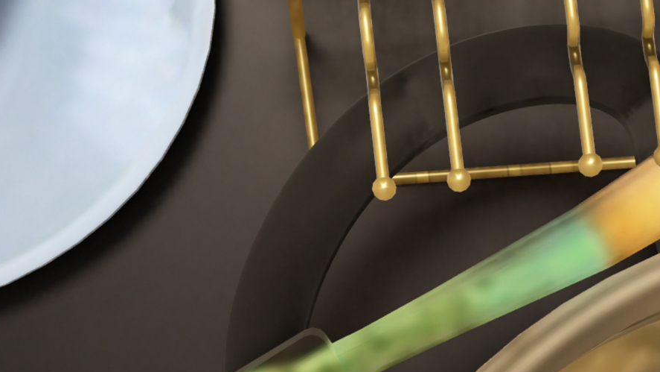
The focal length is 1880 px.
- How do the spatula at (469, 295) and the gold cutlery rack at (384, 188) compare, which is closer to the camera?
- The gold cutlery rack.
- How far would I have to move to get from the spatula at (469, 295) to the surface at (271, 178) in a straight line?
- ~12.6 cm.
- Check if the surface at (492, 264) is closer to camera than the surface at (507, 113).
- Yes.
- I'd like the distance from the camera to the surface at (109, 186).
- ~44.4 cm.
- Camera-to-surface at (447, 15) range?
- ~46.7 cm.
- Work out how far the surface at (271, 178) is from the camera's viewpoint.
- ~46.7 cm.
- I need to know: is the surface at (85, 274) over 100 cm from the camera?
- No.
